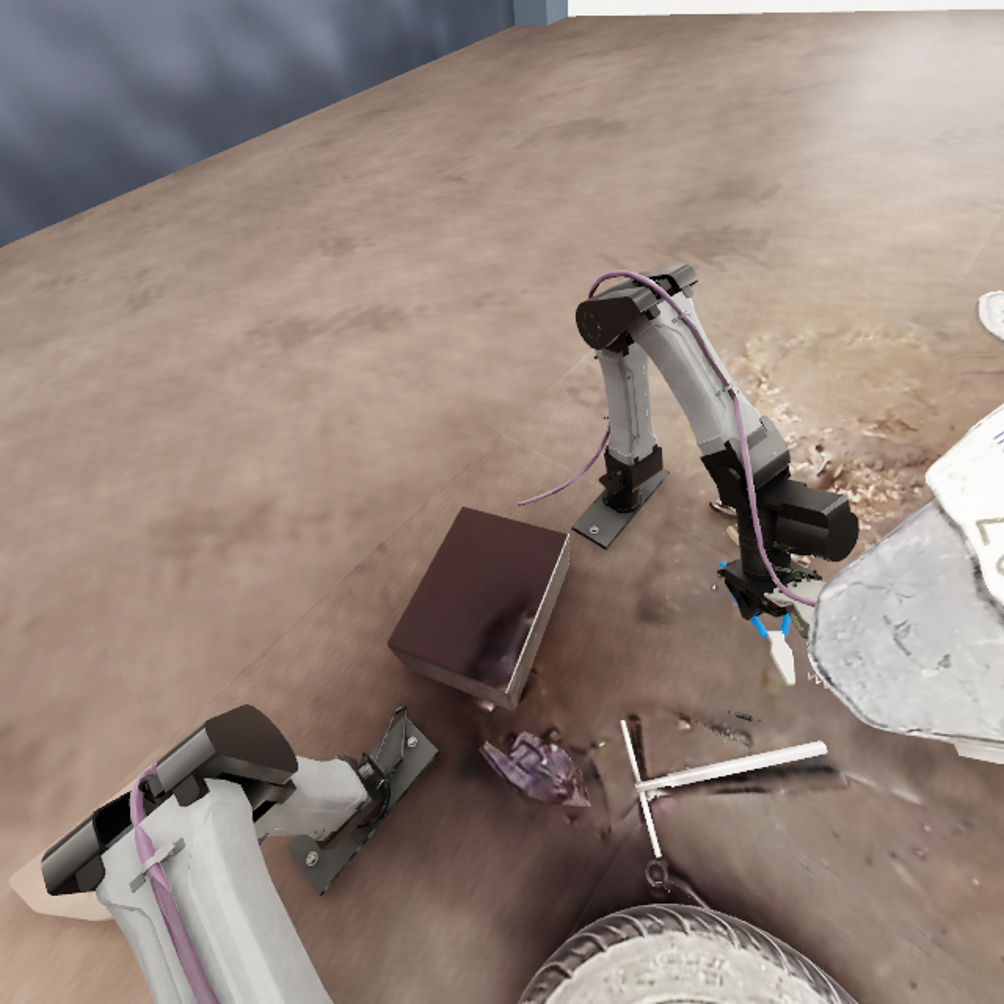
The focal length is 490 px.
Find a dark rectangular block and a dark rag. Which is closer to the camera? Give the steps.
Dark rectangular block: pixel (501, 565), depth: about 74.6 cm
Dark rag: pixel (527, 755), depth: about 66.7 cm
Depths: 66.7 < 74.6
Closer: dark rag
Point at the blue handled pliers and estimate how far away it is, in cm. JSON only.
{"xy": [777, 645], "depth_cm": 67.5}
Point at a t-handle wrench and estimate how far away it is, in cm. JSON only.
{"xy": [741, 766], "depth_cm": 61.9}
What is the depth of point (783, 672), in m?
0.652
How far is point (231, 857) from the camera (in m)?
0.255
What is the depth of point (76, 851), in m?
0.249
